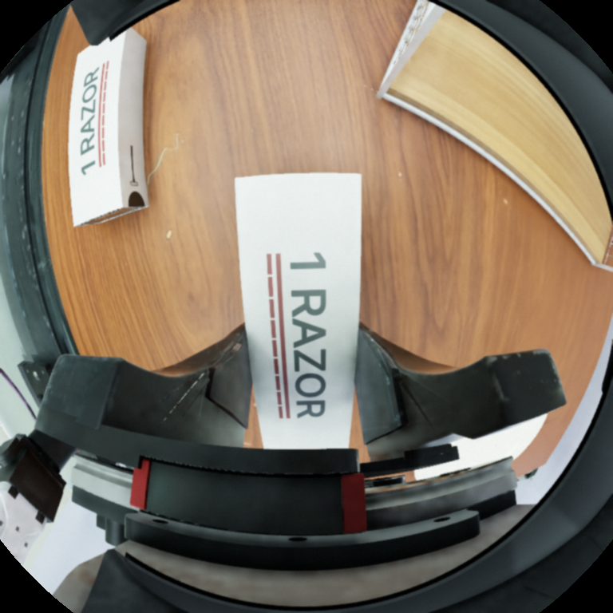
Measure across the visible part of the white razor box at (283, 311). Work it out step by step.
Actual size: about 5.5 cm
Edges: (243, 311), (358, 311)
Apparent size = 358 - 243 = 115 px
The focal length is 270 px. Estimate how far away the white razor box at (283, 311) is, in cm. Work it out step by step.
Distance = focal length * actual size / apparent size = 270 * 5.5 / 115 = 12.9 cm
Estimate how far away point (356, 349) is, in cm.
13.2
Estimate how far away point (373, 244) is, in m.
0.181
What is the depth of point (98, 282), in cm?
19.2
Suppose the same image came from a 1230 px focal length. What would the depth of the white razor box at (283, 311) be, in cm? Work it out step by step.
Distance = focal length * actual size / apparent size = 1230 * 5.5 / 115 = 58.8 cm
